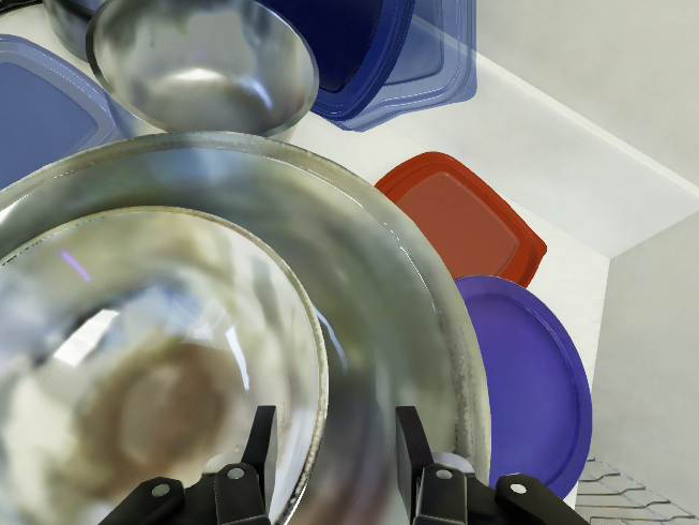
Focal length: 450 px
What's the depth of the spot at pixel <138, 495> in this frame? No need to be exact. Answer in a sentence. It's roughly 4 inches from the lens.
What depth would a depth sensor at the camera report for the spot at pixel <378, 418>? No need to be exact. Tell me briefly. 9 inches, roughly.
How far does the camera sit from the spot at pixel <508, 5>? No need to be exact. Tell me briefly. 15 inches.
